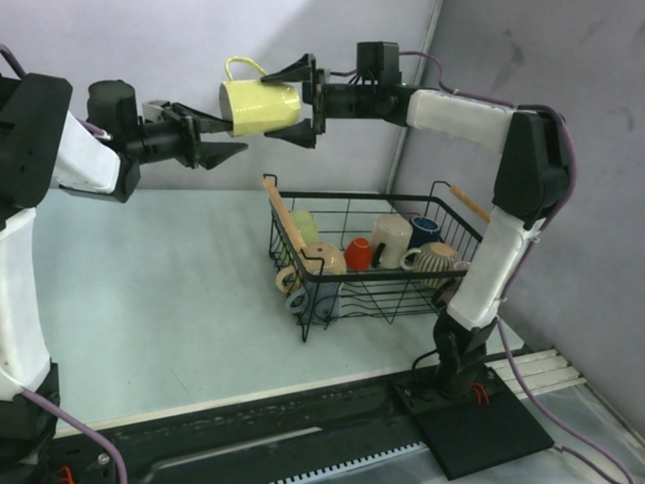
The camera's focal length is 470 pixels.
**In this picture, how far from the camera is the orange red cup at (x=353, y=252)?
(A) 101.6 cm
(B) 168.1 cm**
A

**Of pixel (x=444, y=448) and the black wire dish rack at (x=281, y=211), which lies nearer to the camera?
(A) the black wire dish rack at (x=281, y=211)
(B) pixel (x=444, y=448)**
B

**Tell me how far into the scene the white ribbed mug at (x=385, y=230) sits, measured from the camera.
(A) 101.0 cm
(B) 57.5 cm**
A

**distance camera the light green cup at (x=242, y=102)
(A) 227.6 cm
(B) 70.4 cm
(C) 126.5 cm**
B

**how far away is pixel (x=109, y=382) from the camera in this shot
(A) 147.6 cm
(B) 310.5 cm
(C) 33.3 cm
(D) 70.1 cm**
D

